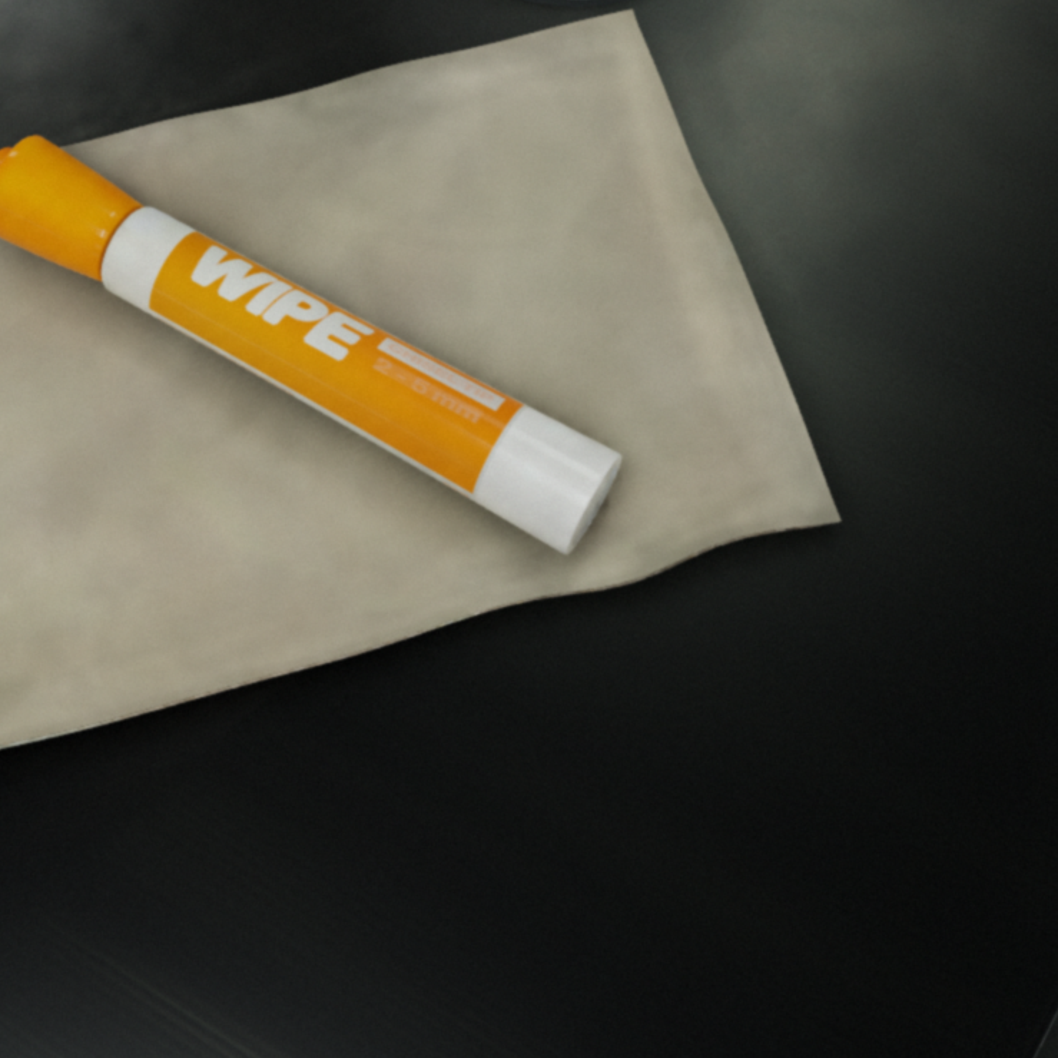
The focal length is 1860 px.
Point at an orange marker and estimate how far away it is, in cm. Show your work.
Pixel: (254, 327)
Edges: (117, 229), (598, 508)
Span in pixels = √((598 - 117)² + (508 - 229)²) = 556 px
Physical span ≈ 9.3 cm
Distance = focal length × physical span / span in pixels = 1860 × 9.3 / 556 = 31.1 cm
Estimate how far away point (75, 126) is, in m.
0.344
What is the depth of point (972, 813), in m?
0.291
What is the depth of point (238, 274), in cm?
30.9
